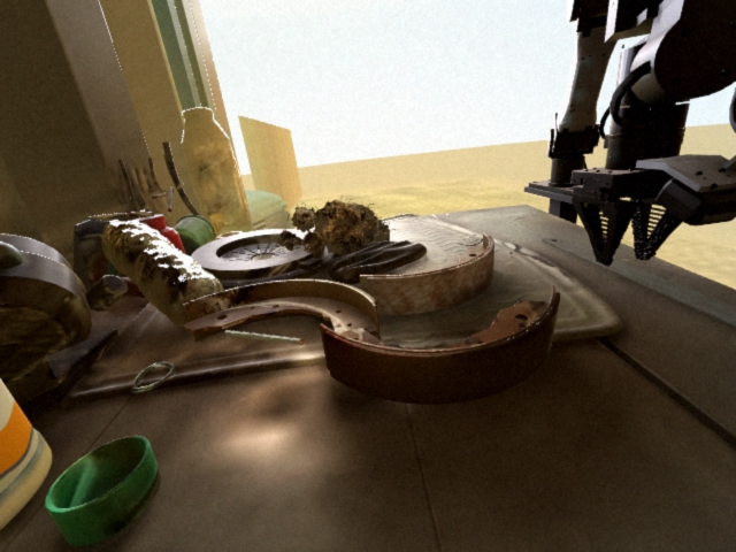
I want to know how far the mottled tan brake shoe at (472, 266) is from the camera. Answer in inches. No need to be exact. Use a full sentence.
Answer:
The mottled tan brake shoe at (472, 266) sits 13 inches from the camera.
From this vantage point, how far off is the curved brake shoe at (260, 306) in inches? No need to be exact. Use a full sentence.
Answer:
The range from the camera to the curved brake shoe at (260, 306) is 13 inches.
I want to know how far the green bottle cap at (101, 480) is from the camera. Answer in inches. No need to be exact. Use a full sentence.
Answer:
From where the picture was taken, the green bottle cap at (101, 480) is about 7 inches away.
